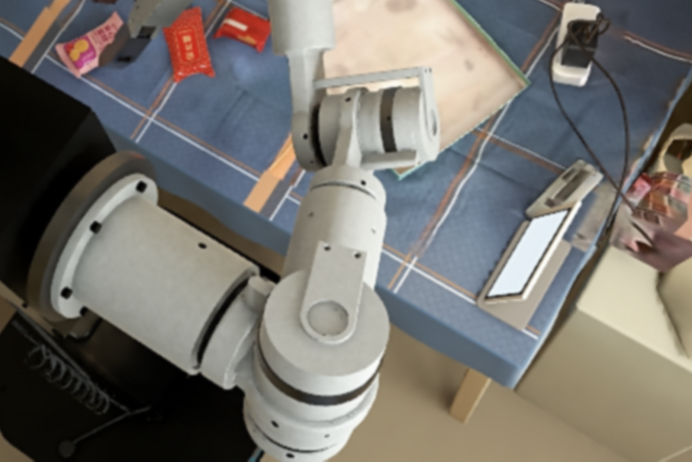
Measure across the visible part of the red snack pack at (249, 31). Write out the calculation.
Real span ≈ 7.3 cm
Edges: (222, 22), (266, 38)
Apparent span = √((266 - 222)² + (38 - 22)²) = 47 px
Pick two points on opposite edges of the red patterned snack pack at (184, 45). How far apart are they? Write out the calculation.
Real span ≈ 5.7 cm
Edges: (168, 50), (205, 41)
Apparent span = √((205 - 168)² + (50 - 41)²) = 38 px
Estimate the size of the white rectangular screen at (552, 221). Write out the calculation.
Real span ≈ 25.2 cm
Edges: (497, 319), (586, 163)
Apparent span = √((586 - 497)² + (319 - 163)²) = 180 px
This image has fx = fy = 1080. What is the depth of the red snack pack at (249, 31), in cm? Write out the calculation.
Distance from the camera = focal length · real span / apparent span = 1080 · 7.3 / 47 = 167.7 cm
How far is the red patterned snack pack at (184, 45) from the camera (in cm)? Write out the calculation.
Distance from the camera = focal length · real span / apparent span = 1080 · 5.7 / 38 = 162.0 cm
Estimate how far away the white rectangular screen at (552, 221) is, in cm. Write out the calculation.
Distance from the camera = focal length · real span / apparent span = 1080 · 25.2 / 180 = 151.2 cm
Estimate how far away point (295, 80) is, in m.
1.213
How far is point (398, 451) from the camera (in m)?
2.118
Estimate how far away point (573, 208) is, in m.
1.358
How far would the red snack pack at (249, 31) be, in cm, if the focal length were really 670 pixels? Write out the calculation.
Distance from the camera = focal length · real span / apparent span = 670 · 7.3 / 47 = 104.1 cm
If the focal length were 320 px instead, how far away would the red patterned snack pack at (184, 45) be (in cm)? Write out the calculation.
Distance from the camera = focal length · real span / apparent span = 320 · 5.7 / 38 = 48.0 cm
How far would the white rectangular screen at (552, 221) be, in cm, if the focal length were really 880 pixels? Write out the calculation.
Distance from the camera = focal length · real span / apparent span = 880 · 25.2 / 180 = 123.2 cm
